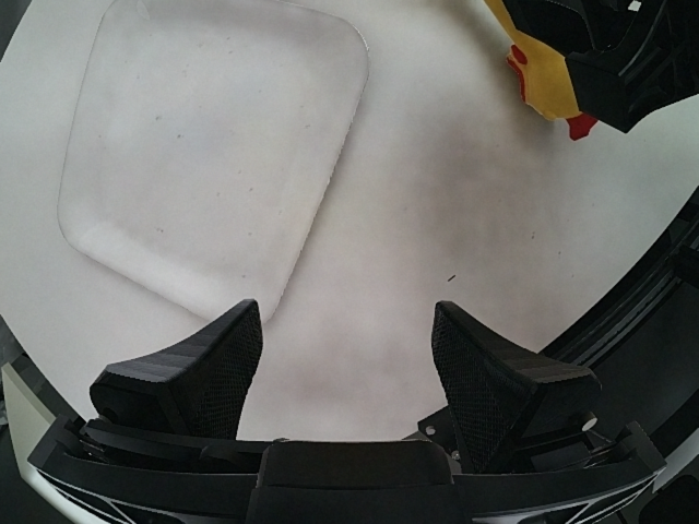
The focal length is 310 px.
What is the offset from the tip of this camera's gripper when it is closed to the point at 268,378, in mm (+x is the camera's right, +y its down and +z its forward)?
(-74, 82, 142)

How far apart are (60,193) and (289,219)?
21.6cm

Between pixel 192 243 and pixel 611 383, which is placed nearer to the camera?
pixel 192 243

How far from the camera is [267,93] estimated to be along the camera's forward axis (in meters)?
0.184

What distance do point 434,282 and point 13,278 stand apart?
20.71 inches

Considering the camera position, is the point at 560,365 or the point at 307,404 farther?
the point at 307,404

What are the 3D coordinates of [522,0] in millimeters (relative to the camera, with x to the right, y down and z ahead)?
(77, -116, 90)

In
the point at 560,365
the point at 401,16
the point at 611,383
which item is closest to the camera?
the point at 560,365

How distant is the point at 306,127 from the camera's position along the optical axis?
190 mm

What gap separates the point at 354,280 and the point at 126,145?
0.214 m

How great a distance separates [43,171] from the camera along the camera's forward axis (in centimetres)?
20.7

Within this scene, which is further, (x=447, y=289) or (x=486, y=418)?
(x=447, y=289)

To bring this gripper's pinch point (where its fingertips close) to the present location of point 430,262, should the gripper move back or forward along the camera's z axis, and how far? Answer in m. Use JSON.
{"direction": "forward", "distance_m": 0.100}

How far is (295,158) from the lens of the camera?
7.75 inches

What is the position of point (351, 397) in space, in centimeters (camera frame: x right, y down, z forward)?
(0.2, 12.4, 26.9)

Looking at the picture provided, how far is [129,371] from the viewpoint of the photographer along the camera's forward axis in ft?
0.182

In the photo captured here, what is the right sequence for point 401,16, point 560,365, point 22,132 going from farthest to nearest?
point 22,132, point 401,16, point 560,365

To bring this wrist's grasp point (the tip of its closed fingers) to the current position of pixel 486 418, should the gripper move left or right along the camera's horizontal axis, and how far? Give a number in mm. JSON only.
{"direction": "right", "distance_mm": 38}

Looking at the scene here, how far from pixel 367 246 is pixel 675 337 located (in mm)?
486

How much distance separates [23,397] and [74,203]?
0.576m

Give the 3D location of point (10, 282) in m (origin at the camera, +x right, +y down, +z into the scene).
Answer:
(-0.479, 0.029, 0.256)

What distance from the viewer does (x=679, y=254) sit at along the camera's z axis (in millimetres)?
235

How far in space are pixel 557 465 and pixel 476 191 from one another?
188 millimetres

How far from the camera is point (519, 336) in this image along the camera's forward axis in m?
0.243

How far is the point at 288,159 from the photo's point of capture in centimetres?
19.8

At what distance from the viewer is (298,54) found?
0.565ft

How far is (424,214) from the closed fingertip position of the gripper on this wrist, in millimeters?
118
